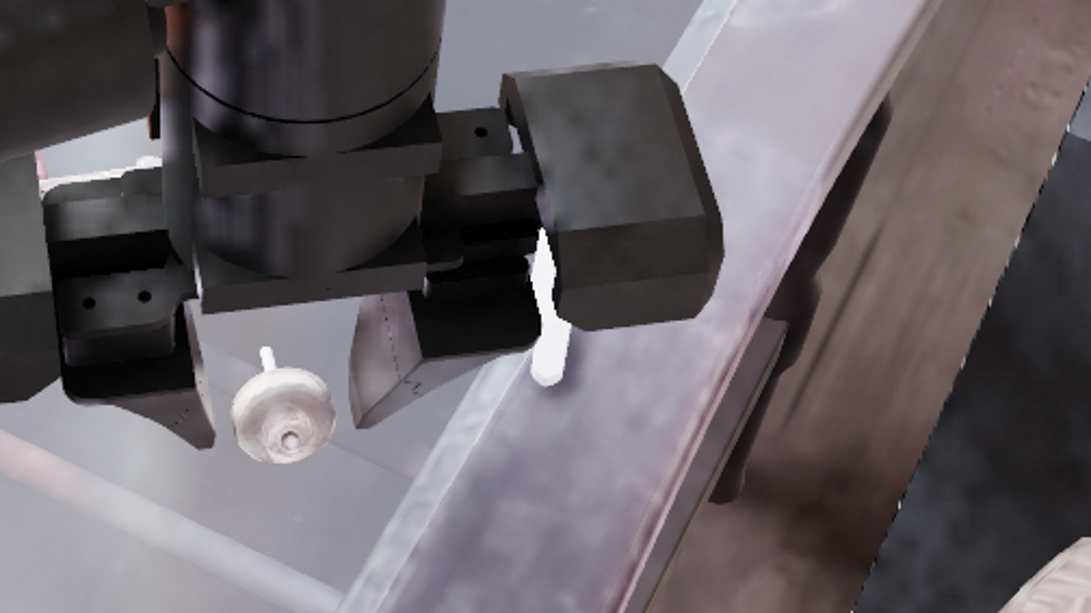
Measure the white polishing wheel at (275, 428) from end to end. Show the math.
Actual size ≈ 2.6 cm
Opposite edges: (258, 461), (307, 372)
Size in pixels = √((307 - 258)² + (461 - 372)²) = 102 px
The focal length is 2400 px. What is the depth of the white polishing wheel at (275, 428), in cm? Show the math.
Depth = focal length × actual size / size in pixels = 2400 × 2.6 / 102 = 61.2 cm
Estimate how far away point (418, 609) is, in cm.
58.6
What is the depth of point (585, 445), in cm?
61.7
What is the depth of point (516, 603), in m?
0.589
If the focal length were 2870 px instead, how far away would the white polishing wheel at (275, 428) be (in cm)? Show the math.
Depth = focal length × actual size / size in pixels = 2870 × 2.6 / 102 = 73.2 cm
